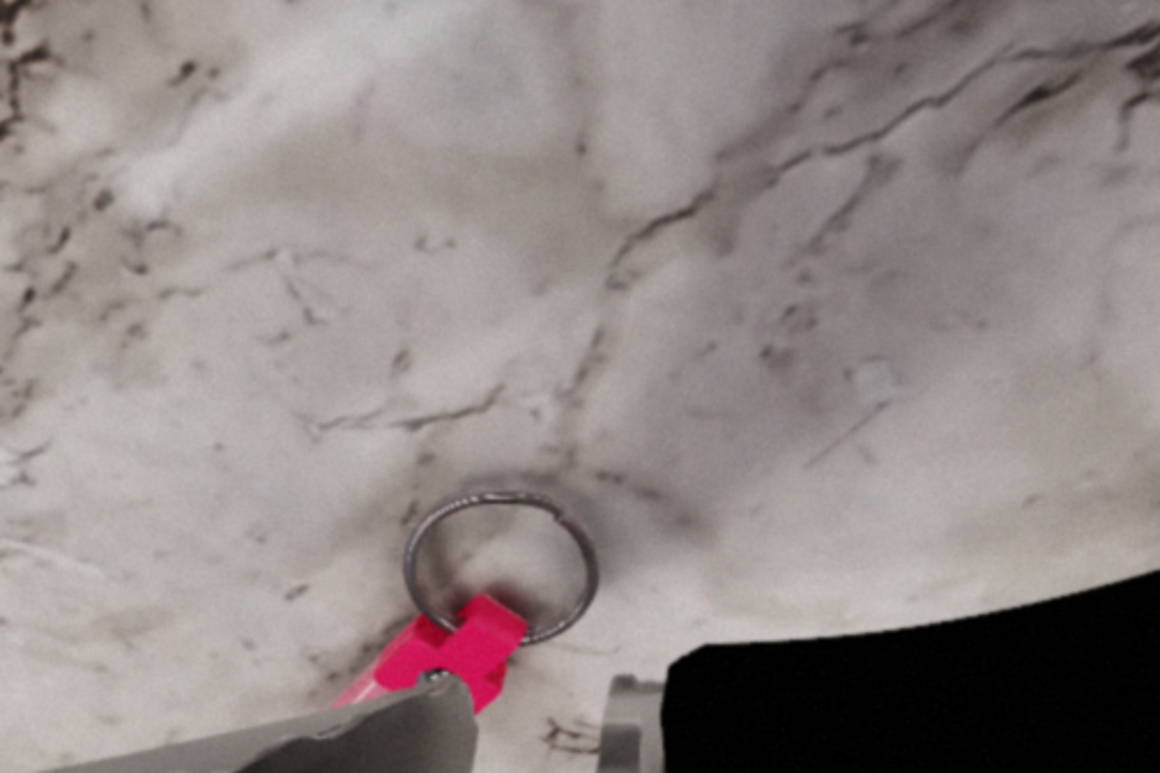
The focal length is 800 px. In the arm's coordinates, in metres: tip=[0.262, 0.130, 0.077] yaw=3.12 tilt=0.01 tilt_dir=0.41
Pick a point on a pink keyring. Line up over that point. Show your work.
Pink keyring: at (415, 663)
Going straight down, the gripper lands at: (569, 514)
Error right in the picture ≈ -0.025 m
Error up in the picture ≈ -0.023 m
Picture right, in the arm's axes = (cos(yaw), sin(yaw)) = (cos(3.12), sin(3.12)) = (-1.000, 0.022)
Picture up, in the arm's axes = (-sin(yaw), cos(yaw)) = (-0.022, -1.000)
Move = error right × picture right + error up × picture up = -0.025 × (-1.000, 0.022) + (-0.023) × (-0.022, -1.000) = (0.026, 0.022) m
New position = tip + move = (0.262, 0.130) + (0.026, 0.022) = (0.288, 0.152) m
Length of the move = √(0.026² + 0.022²) = 0.034 m
Already lined up (within 0.02 m)? 0.034 ≥ 0.02, so no
